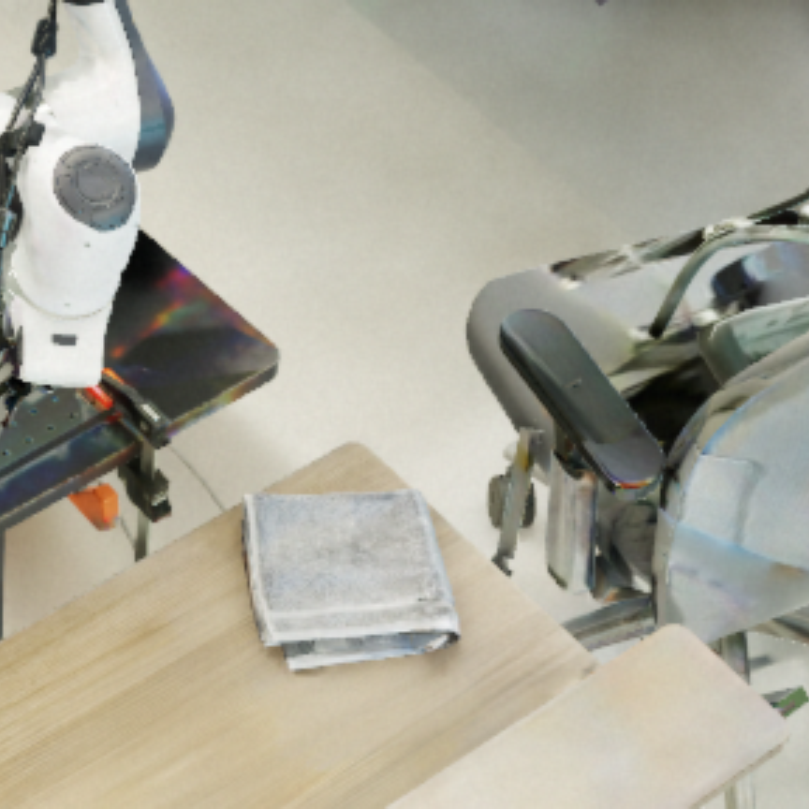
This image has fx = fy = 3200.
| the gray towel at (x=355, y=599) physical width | 0.6 feet |
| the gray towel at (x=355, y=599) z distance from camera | 9.3 feet |
